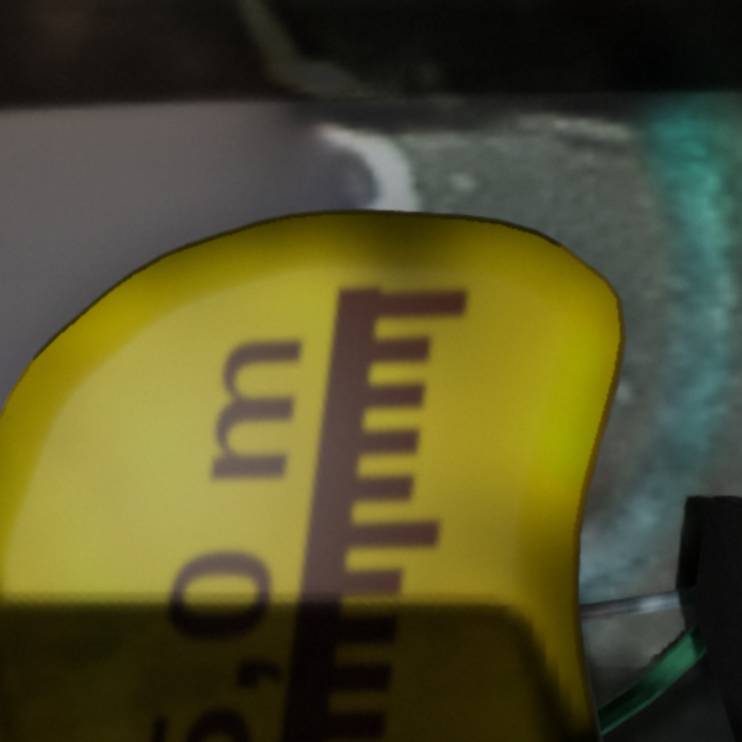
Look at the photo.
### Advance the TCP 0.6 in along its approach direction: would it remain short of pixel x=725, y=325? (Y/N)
Y.

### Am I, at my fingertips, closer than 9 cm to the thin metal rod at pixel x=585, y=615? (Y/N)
Y.

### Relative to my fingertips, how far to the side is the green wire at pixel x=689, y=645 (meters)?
Right 0.048 m.

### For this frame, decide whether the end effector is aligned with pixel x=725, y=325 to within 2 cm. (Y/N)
N.

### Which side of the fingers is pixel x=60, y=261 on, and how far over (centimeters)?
Left 3.5 cm.

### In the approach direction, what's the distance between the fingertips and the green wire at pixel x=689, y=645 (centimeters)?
~1.3 cm.

